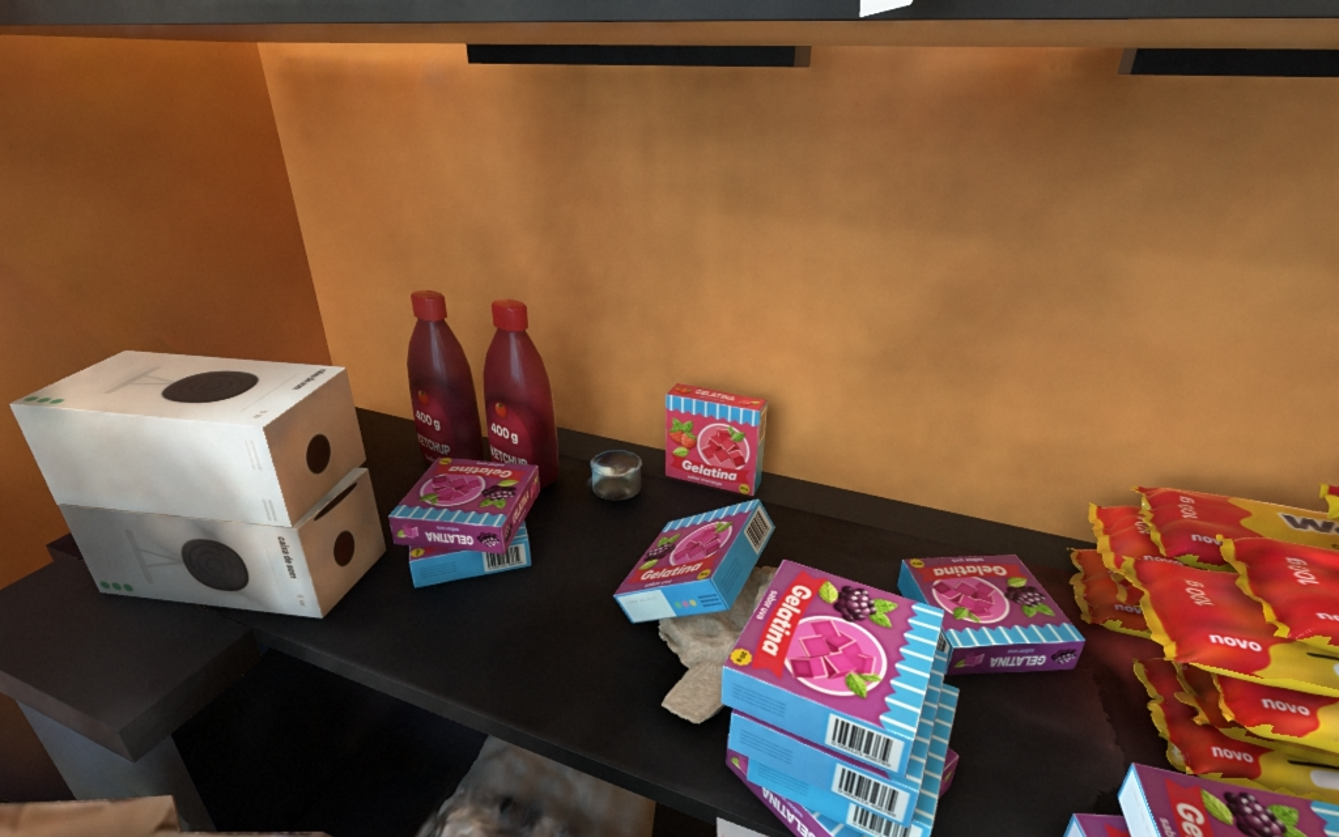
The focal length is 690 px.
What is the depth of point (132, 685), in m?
0.436
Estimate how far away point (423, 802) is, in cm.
57.8
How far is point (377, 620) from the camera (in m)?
0.489
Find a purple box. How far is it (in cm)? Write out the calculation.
Pixel: (459, 517)
Edge pixels: (402, 498), (528, 510)
Span in the image = √((528 - 402)² + (510 - 498)²) = 127 px
Actual span ≈ 9.6 cm
Distance from the camera = focal length · actual span / span in the image = 690 · 9.6 / 127 = 52.2 cm
